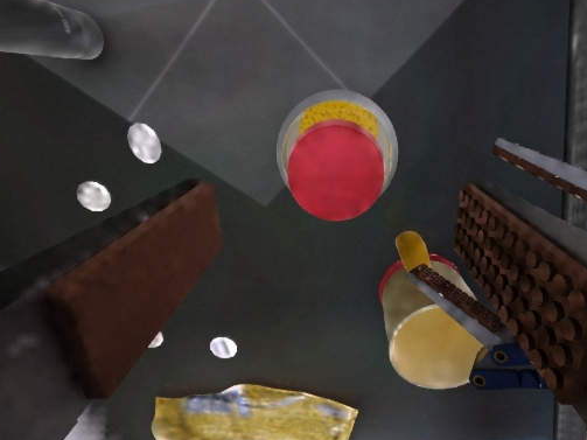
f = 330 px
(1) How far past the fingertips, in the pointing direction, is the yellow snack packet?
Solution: 190 mm.
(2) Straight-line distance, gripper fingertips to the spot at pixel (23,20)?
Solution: 242 mm.
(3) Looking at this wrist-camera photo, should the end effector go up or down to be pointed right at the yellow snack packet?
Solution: Down.
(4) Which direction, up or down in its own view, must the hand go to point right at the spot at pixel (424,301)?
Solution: Down.
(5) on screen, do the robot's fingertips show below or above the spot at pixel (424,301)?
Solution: Above.
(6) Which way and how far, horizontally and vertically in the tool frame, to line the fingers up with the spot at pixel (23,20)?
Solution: Left by 190 mm, up by 72 mm.
